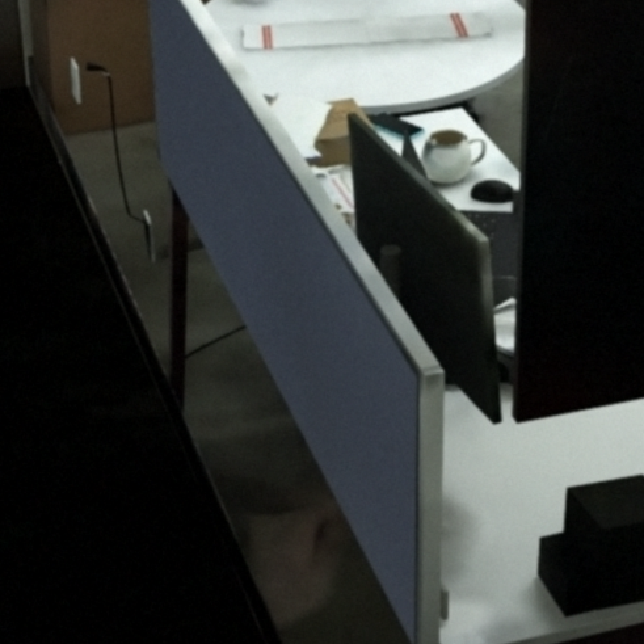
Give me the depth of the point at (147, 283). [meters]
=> about 5.66 meters
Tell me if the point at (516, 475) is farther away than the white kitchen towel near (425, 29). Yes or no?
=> no
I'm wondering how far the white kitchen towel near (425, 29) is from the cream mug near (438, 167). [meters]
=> about 0.85 meters
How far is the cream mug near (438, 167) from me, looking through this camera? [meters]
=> about 4.55 meters
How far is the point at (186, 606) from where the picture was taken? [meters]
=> about 4.49 meters
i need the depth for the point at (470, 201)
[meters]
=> about 4.52 meters
